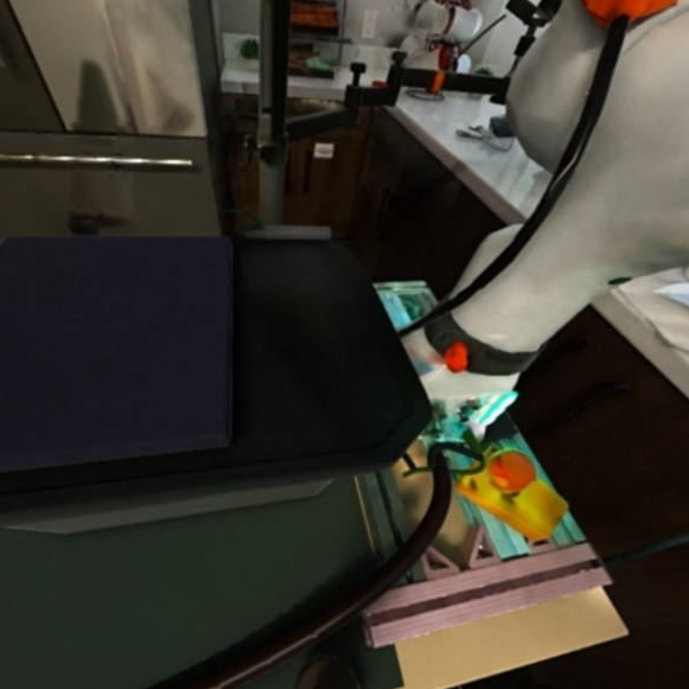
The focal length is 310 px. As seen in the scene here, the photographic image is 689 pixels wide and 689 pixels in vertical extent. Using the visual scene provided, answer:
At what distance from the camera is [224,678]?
0.847ft

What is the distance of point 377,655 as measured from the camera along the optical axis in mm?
313

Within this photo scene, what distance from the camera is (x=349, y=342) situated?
0.313m

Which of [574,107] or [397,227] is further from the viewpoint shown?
[397,227]

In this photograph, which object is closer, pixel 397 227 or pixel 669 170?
pixel 669 170

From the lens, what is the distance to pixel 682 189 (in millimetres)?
182

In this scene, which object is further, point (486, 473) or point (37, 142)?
point (37, 142)

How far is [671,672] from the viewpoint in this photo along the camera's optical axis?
1.899 feet

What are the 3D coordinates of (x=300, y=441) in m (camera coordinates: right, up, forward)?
(-0.038, -0.075, 0.236)

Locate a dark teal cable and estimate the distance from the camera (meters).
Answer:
(659, 546), 0.499 meters

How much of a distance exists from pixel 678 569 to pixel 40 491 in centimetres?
85.3

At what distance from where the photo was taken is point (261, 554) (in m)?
0.341

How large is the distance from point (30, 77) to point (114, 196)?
0.365 meters

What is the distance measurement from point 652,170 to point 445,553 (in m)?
0.400

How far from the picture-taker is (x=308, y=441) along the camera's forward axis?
0.238 m

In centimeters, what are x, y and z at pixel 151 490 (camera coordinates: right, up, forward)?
(-13.0, -9.6, 18.9)

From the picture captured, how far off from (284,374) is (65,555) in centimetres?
31.6

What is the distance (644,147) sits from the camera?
0.192m
